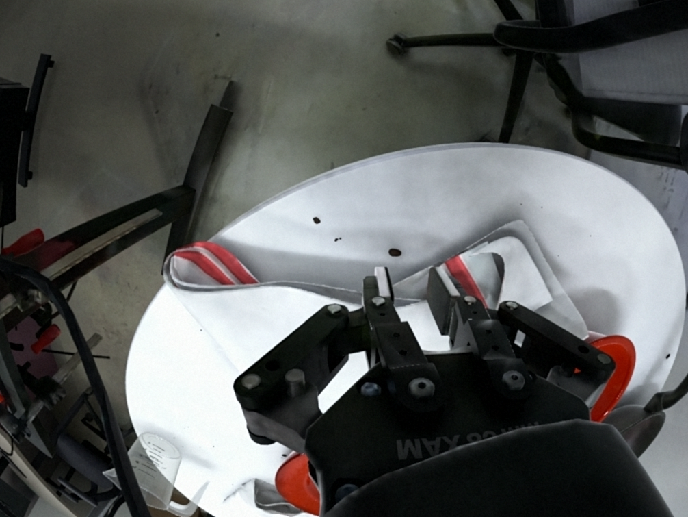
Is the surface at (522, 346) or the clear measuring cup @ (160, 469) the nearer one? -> The surface at (522, 346)
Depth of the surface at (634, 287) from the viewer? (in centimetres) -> 22.1cm
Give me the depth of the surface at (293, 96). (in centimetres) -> 81.4cm
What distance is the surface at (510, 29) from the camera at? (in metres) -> 0.321m
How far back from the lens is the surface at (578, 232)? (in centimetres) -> 20.1cm
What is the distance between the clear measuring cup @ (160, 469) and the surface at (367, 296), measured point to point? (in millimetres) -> 360mm
